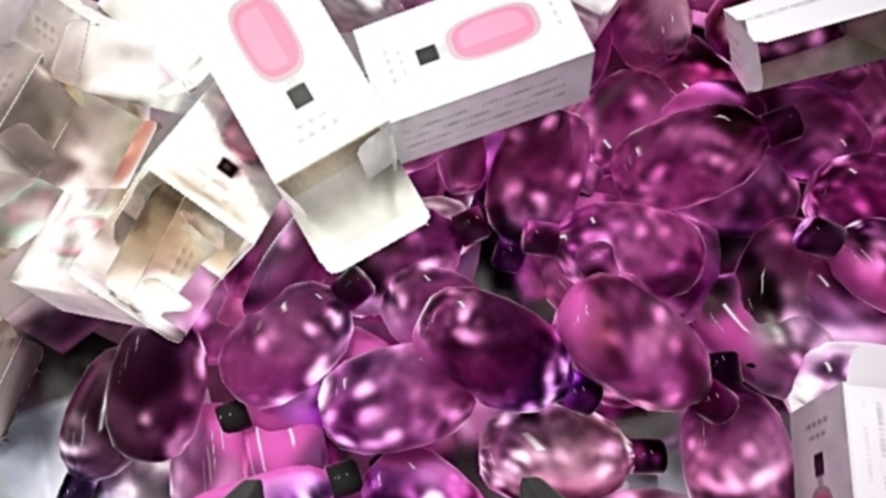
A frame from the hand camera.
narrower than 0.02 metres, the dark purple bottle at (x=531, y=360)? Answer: no
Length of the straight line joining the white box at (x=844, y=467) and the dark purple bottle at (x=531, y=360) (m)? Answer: 0.103 metres
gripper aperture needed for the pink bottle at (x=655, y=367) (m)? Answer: 0.039 metres
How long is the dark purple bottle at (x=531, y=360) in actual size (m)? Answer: 0.074 metres
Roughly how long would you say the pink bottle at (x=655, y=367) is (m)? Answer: 0.062 metres
